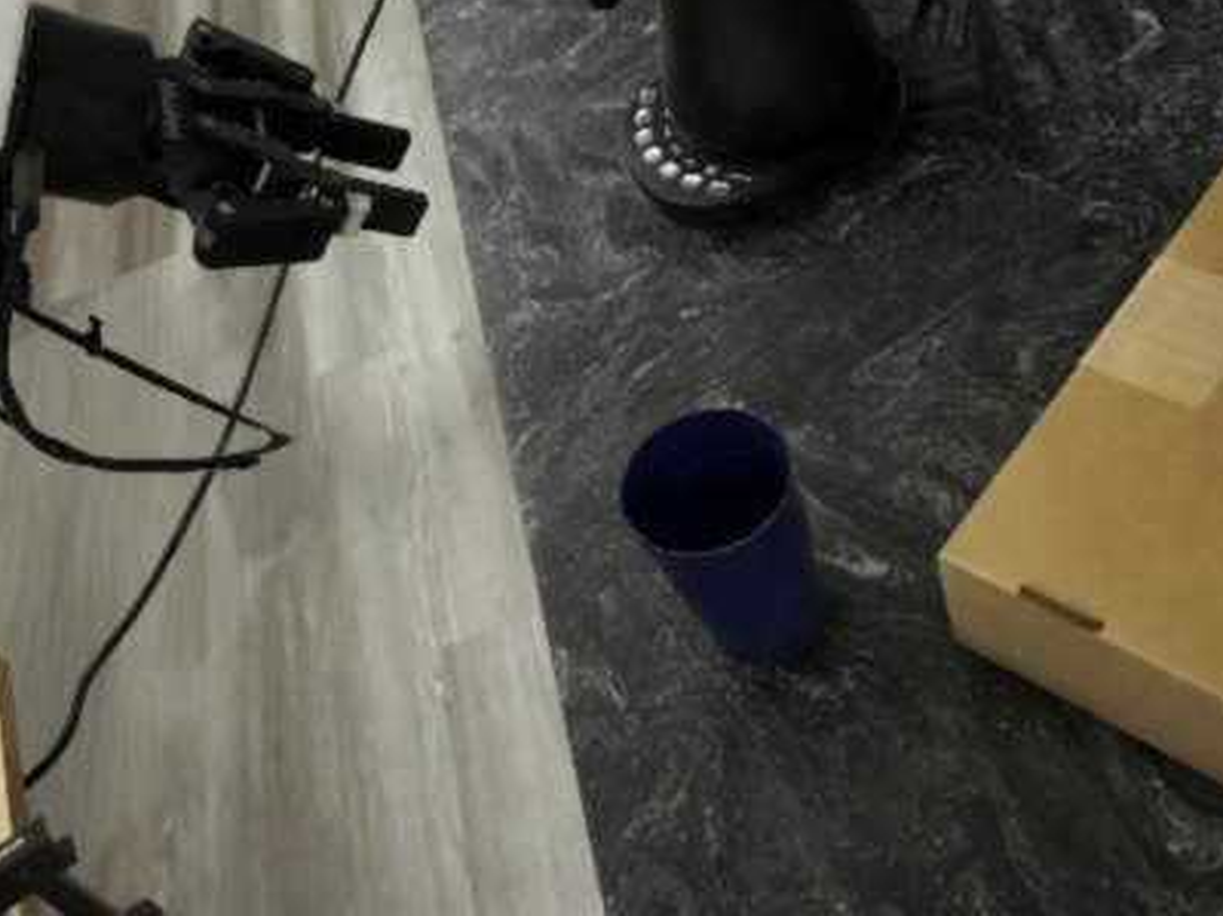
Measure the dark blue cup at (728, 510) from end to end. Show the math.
True size: about 13.2 cm
Endpoints: (662, 423), (818, 630)
Apparent size = sqrt((818 - 662)^2 + (630 - 423)^2) = 259 px
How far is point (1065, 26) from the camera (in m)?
0.963
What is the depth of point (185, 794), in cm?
184.0
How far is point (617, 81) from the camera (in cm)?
107.4
